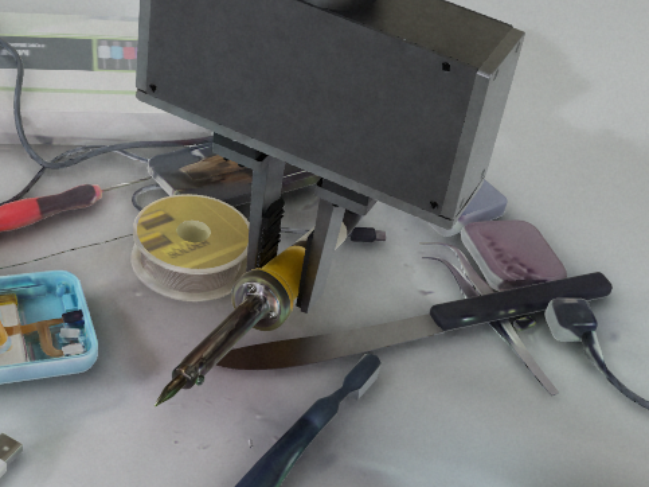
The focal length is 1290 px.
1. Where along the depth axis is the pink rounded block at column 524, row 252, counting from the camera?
737 mm
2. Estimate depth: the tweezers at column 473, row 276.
716 mm
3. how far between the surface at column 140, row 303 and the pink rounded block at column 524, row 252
222 mm
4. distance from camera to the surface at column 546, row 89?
890 mm
